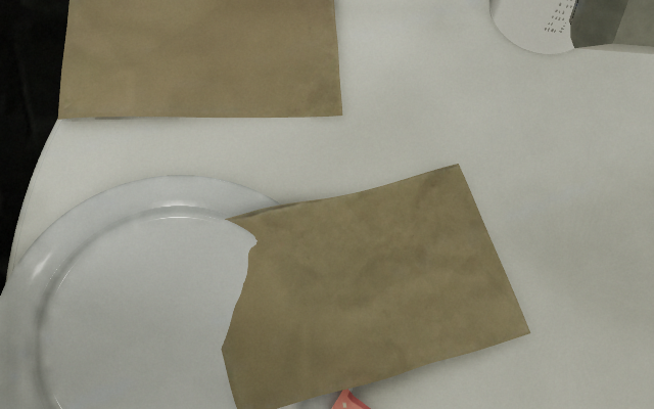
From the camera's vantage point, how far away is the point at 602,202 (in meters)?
0.513

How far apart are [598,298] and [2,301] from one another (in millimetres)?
321

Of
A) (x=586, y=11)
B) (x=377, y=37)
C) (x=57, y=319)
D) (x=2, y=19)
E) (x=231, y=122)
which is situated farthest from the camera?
(x=2, y=19)

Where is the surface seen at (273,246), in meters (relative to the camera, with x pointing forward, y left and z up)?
(0.469, 0.029, -0.023)

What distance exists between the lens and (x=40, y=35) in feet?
4.409

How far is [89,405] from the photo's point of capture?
426 mm

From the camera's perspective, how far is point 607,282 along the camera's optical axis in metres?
0.492

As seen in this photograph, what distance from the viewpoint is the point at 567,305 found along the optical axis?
484 millimetres

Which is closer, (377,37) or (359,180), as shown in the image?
(359,180)

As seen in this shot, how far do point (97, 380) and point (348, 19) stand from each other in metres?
0.266

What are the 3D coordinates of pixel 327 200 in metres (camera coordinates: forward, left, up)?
(0.492, 0.000, 0.002)

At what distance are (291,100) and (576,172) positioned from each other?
174mm

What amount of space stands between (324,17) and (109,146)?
0.506 feet

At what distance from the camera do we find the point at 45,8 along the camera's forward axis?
4.475ft

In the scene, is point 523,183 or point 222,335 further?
point 523,183

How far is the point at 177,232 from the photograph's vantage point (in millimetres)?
467

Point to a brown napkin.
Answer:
(368, 319)

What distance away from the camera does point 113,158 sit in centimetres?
49.5
